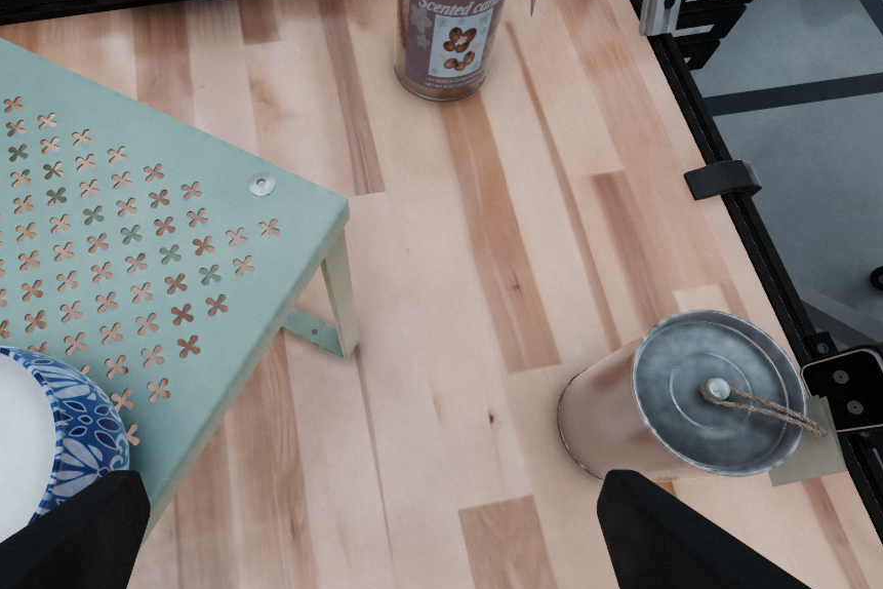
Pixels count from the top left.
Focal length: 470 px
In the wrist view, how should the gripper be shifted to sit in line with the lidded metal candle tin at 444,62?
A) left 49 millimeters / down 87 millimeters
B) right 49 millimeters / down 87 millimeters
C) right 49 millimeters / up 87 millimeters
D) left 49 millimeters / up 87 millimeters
C) right 49 millimeters / up 87 millimeters
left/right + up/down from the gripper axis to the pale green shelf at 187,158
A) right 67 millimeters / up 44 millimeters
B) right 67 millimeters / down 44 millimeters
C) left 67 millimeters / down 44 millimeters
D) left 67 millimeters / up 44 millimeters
D) left 67 millimeters / up 44 millimeters
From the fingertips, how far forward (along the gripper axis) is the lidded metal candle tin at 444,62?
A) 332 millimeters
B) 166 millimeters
A) 332 millimeters
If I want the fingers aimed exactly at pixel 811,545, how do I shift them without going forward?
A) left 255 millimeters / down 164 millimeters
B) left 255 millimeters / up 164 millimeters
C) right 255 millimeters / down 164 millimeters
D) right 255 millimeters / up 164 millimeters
C) right 255 millimeters / down 164 millimeters
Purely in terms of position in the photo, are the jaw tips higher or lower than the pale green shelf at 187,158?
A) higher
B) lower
B) lower
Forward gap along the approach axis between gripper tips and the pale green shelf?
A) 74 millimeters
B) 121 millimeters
B) 121 millimeters
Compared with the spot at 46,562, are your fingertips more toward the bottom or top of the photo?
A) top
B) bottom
A) top
